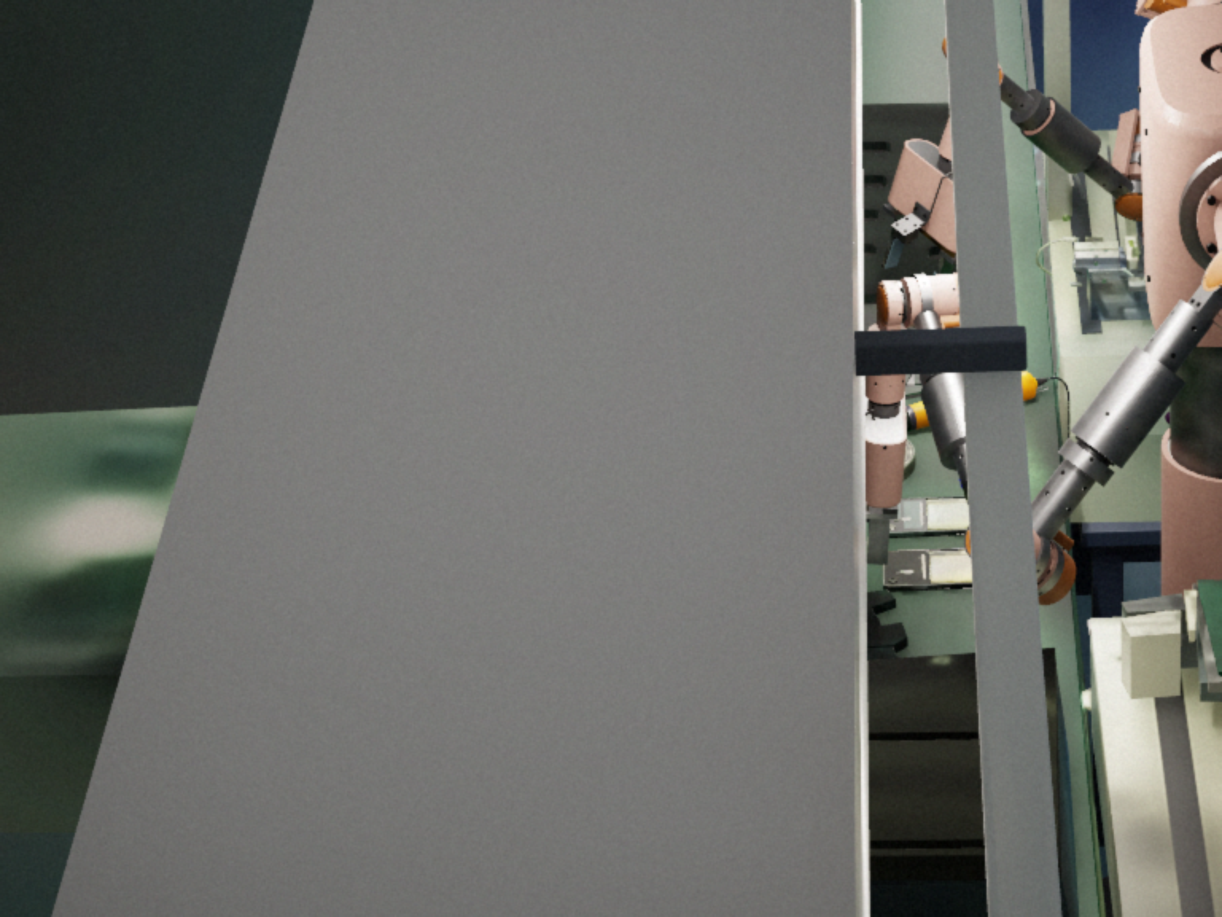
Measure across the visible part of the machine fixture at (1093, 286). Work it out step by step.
Actual span ≈ 10.7 cm
Edge pixels: (1089, 237), (1096, 319)
Apparent span = √((1096 − 1089)² + (319 − 237)²) = 82 px
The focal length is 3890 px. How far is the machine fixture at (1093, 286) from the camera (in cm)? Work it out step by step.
Depth = focal length × actual span ÷ apparent span = 3890 × 10.7 ÷ 82 = 507.6 cm
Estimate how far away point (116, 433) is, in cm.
489.9
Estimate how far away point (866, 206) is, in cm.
526.2
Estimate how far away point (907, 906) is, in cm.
378.7
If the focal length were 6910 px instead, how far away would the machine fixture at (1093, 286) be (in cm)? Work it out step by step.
Depth = focal length × actual span ÷ apparent span = 6910 × 10.7 ÷ 82 = 901.7 cm
